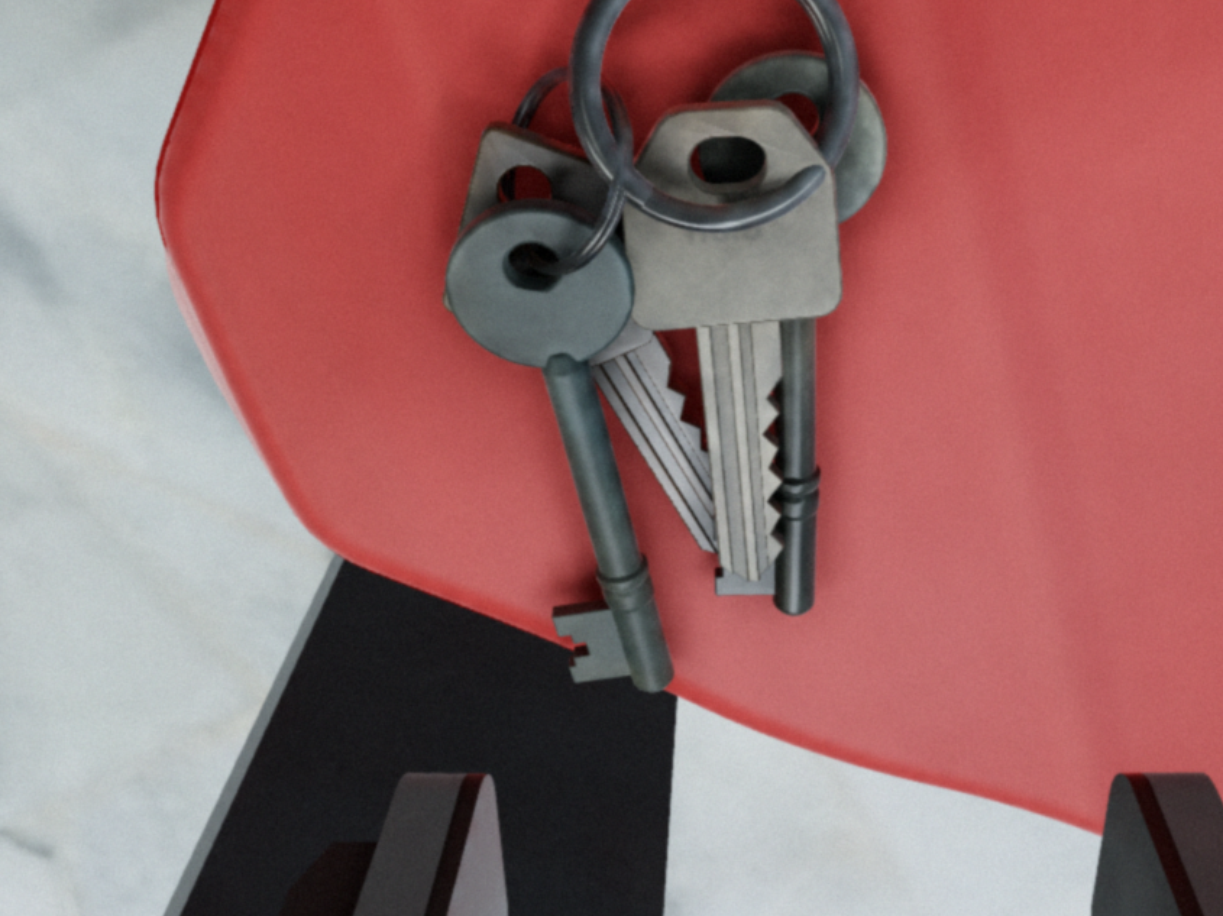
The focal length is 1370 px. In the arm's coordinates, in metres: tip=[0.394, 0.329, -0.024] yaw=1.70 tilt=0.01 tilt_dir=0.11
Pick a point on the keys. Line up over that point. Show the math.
Keys: at (705, 256)
Where the gripper would land: (781, 474)
Offset right in the image ≈ -0.009 m
Offset up in the image ≈ 0.031 m
Image right, in the arm's axes = (cos(yaw), sin(yaw)) = (cos(1.70), sin(1.70)) = (-0.129, 0.992)
Image up, in the arm's axes = (-sin(yaw), cos(yaw)) = (-0.992, -0.129)
Move = offset right × image right + offset up × image up = -0.009 × (-0.129, 0.992) + 0.031 × (-0.992, -0.129) = (-0.030, -0.013) m
Goal = tip + move = (0.394, 0.329) + (-0.030, -0.013) = (0.364, 0.316) m
Length of the move = √((-0.030)² + (-0.013)²) = 0.033 m
Lined up already (within 0.02 m)? 0.033 ≥ 0.02, so no
